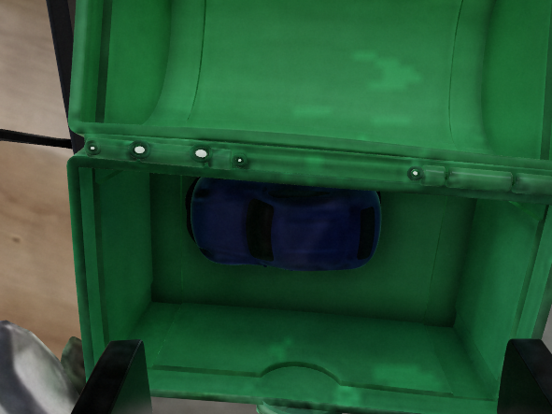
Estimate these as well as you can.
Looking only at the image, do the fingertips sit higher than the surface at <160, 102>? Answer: No.
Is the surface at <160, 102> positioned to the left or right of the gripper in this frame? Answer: The surface at <160, 102>? left.
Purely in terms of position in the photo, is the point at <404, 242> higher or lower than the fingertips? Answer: In the photo, the point at <404, 242> appears higher than the fingertips.
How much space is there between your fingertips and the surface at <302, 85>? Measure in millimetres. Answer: My estimate: 95 mm.
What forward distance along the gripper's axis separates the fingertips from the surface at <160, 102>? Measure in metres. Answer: Looks like 0.076 m.
